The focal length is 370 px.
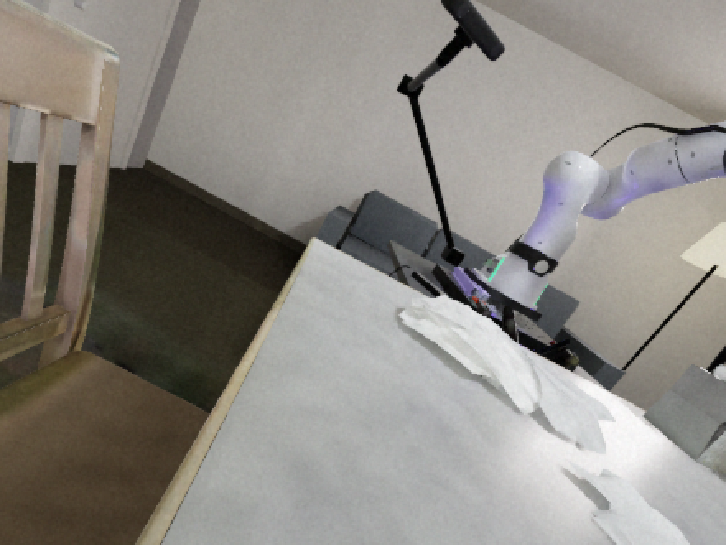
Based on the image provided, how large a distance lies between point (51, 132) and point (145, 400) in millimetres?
394

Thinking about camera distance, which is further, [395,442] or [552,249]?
[552,249]

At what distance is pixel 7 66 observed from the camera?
0.339 metres

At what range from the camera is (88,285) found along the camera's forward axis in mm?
518

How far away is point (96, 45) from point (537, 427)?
69.1cm

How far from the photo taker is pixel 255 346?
27.0 cm

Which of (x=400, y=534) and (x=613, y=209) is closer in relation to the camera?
(x=400, y=534)

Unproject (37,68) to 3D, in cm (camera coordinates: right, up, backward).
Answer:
(-36.1, 22.5, -36.7)

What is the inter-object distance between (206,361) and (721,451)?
139.7 centimetres

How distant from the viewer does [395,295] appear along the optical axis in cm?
63.5

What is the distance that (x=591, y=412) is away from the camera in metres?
0.523

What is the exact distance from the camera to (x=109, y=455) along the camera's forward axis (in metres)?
0.431

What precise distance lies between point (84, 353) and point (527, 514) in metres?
0.633

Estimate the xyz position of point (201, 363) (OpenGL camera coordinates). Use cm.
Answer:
(-63.8, -35.6, -136.0)

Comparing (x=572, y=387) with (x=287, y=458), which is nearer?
(x=287, y=458)

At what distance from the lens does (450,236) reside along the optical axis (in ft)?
4.012

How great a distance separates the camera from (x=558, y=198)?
38.86 inches
